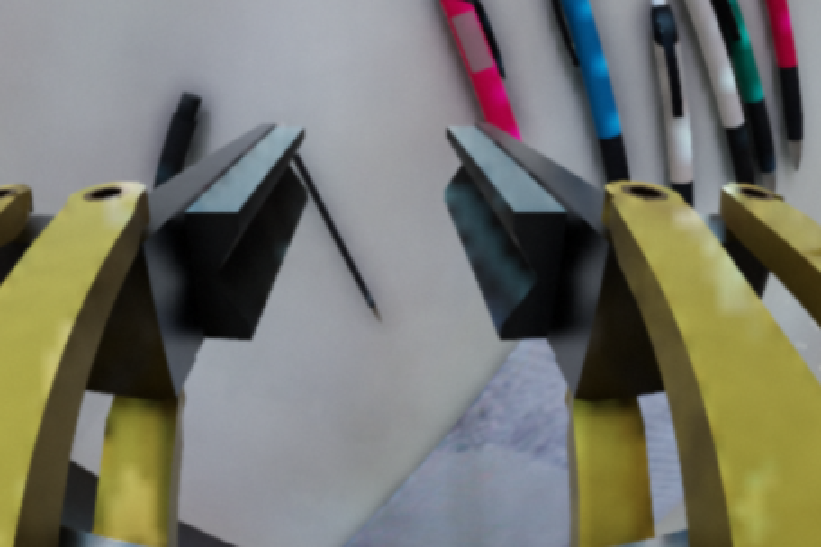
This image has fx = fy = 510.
Measure how far the green pen at (758, 112) is from the gripper's fingertips.
Something like 18.6 centimetres.

wrist camera vertical offset from the gripper's centerline to the pink-red pen at (785, 40)
Shift 5.1 centimetres up to line up.

Could you tell me the side and height adjustment to line the gripper up with the spot at pixel (661, 72)?
It needs 11.9 centimetres right and 2.7 centimetres up.

